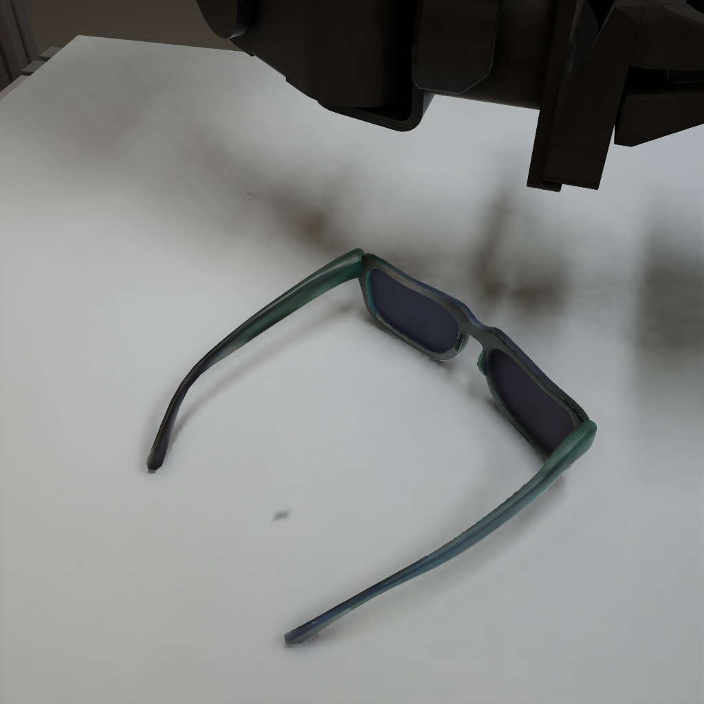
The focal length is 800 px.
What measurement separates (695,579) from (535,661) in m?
0.073

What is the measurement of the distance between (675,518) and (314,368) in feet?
0.563

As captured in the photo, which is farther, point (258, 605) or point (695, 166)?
point (695, 166)

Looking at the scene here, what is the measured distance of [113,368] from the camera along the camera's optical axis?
1.266 ft

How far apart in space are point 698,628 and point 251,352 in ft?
0.742

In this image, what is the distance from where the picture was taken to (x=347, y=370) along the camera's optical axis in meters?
0.384

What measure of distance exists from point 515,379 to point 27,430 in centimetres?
21.8

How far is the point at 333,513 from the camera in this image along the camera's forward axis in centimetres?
32.5

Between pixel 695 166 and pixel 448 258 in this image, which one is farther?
pixel 695 166

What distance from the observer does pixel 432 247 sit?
1.489 feet

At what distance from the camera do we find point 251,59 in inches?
24.99

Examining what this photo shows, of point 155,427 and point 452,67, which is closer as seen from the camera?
point 452,67

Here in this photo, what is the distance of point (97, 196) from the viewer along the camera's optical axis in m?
0.495

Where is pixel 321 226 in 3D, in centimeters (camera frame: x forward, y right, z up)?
(47.0, -1.8, 7.4)

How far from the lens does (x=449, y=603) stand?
0.971 ft

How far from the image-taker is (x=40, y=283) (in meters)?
0.433

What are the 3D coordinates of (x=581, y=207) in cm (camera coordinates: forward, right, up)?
(48.2, 13.9, 8.7)
